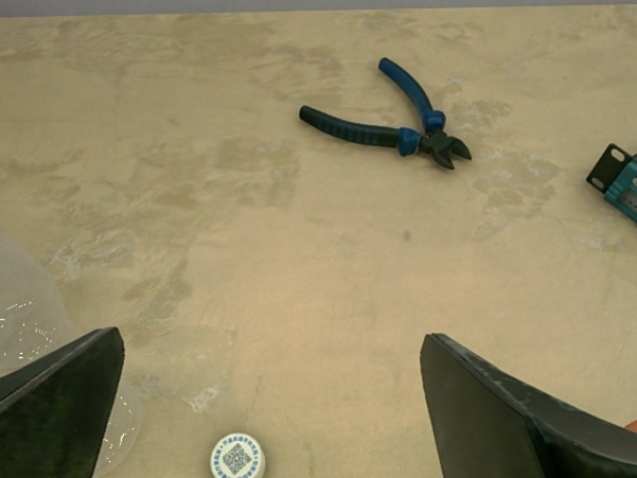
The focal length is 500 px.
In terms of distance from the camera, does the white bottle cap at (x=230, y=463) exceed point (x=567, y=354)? nope
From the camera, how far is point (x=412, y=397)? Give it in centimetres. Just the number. 30.8
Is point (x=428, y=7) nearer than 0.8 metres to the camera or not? yep
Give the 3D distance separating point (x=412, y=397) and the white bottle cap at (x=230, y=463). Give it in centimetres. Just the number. 11.8
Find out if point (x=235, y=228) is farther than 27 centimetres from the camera yep
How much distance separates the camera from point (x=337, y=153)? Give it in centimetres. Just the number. 43.8
